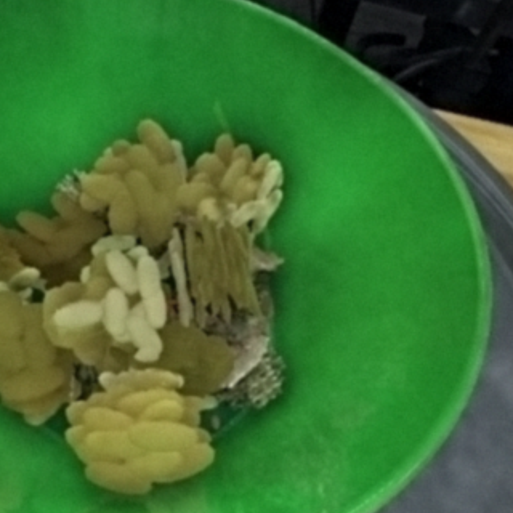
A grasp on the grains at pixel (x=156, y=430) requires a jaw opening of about 3.0 cm.
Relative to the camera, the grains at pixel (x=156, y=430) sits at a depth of 10.7 cm.
